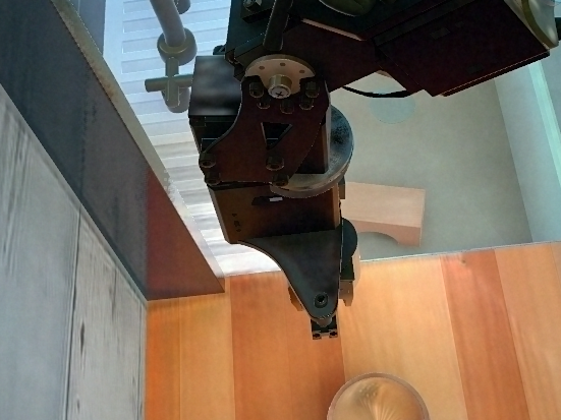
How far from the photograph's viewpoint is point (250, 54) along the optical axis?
22.8 cm

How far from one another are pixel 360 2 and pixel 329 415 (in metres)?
0.23

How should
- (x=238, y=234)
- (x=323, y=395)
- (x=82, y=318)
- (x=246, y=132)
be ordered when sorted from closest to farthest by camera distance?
(x=246, y=132), (x=238, y=234), (x=82, y=318), (x=323, y=395)

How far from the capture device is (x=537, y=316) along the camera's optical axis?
445 mm

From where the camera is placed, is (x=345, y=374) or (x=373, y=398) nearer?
(x=373, y=398)

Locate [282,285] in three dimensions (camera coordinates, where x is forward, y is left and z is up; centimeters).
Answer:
(46.9, -0.1, -4.3)

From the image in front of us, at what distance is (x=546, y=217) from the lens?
0.52 metres

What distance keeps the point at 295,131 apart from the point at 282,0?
0.05 metres

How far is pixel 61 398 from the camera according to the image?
31.9cm

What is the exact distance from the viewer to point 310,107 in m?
0.24

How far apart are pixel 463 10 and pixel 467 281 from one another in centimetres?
29.5

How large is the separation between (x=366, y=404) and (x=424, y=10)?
24.8 cm

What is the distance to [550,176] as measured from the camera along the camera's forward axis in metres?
0.50

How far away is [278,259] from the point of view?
32.6 centimetres

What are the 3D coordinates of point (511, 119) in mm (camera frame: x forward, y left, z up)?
(588, -163, 64)

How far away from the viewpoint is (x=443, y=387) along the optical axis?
17.02 inches

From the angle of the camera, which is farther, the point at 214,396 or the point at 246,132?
the point at 214,396

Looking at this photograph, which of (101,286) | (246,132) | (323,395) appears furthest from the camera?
(323,395)

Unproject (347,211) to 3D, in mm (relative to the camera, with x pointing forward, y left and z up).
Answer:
(557, -45, -1)

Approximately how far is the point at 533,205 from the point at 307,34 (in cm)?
37.4

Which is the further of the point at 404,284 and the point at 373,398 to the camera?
the point at 404,284

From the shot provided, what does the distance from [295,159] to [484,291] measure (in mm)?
223

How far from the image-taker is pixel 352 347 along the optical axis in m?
0.45
